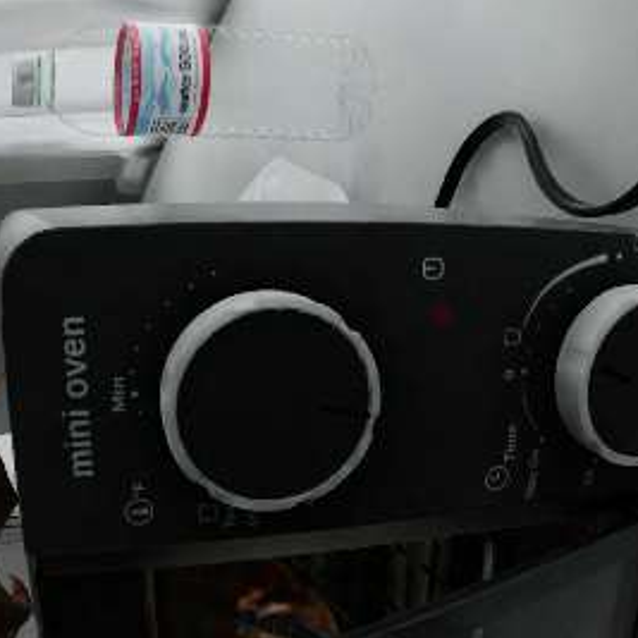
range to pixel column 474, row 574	32 cm
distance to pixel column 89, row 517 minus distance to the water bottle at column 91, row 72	-20 cm
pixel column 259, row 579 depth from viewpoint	30 cm
